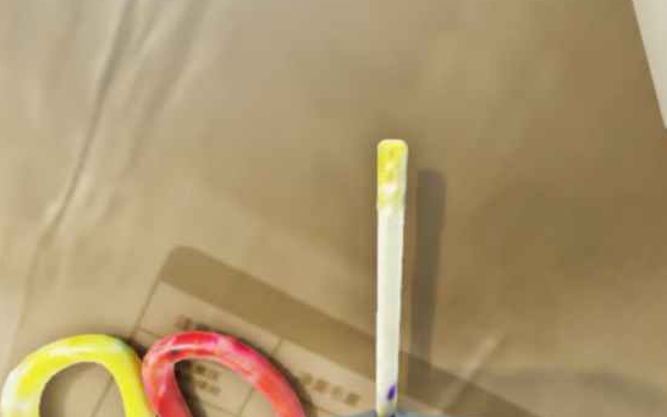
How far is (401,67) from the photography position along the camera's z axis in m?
0.122

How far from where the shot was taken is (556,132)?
0.126 metres

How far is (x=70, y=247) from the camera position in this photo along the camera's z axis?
15.2 cm

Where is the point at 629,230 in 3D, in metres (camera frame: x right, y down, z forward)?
(0.106, 0.008, 0.137)

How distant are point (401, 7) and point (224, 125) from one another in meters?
0.062

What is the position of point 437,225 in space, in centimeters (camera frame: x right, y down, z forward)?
(3.7, 0.6, 13.7)

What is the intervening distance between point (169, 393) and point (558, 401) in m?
0.157

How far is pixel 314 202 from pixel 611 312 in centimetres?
12.1

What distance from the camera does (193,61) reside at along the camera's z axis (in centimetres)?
12.9

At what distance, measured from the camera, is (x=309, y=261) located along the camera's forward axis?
144mm

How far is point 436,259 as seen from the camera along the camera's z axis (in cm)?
14.2

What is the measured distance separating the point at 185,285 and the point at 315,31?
0.096m

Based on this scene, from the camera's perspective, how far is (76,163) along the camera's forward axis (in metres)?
0.142

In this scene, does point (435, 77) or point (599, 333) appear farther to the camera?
point (599, 333)

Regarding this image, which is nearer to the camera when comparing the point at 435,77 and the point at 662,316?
the point at 435,77

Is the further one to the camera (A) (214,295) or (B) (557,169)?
(A) (214,295)

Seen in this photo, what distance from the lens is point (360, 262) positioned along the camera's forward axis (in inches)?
5.62
